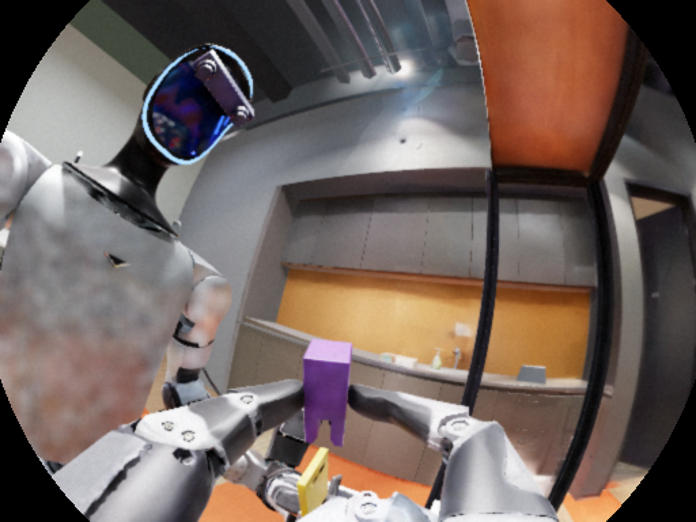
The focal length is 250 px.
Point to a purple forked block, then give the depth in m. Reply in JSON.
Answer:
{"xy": [333, 392], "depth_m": 0.075}

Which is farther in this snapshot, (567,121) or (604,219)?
(604,219)

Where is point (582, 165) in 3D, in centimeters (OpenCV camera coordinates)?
(55.7, -22.8, 38.5)

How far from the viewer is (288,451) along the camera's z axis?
9.48 inches

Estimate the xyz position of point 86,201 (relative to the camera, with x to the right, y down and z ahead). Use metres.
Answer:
(-0.203, -0.046, 0.117)

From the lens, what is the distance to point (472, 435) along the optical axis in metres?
0.041

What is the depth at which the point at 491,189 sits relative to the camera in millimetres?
529

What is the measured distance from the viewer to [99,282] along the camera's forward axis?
128 mm

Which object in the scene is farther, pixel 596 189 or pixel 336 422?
pixel 596 189

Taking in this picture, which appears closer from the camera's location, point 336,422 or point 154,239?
point 336,422

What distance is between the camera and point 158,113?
14.6 cm

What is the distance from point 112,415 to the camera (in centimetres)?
13.8

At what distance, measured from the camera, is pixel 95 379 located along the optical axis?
12.3 centimetres

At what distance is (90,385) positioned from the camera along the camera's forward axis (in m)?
0.117

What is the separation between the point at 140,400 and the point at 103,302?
0.130 metres

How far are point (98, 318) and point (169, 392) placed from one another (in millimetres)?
211

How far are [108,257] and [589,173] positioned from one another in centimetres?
83.4

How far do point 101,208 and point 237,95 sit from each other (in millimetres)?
161
